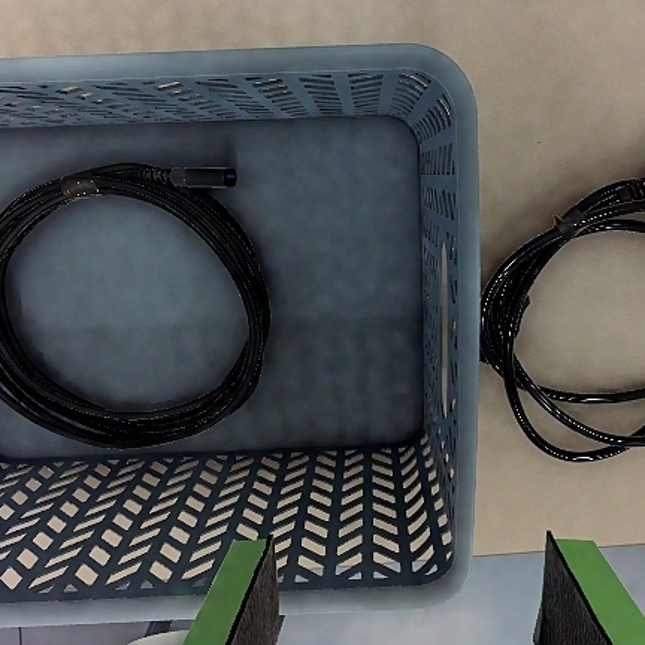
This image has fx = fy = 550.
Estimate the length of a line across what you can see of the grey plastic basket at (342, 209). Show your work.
True size ≈ 22.8 cm
Edges: (136, 52), (157, 621)
Size in pixels = √((157 - 136)² + (621 - 52)²) = 569 px
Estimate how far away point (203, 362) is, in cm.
33.7
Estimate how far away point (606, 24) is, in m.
0.29
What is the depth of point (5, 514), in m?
0.38
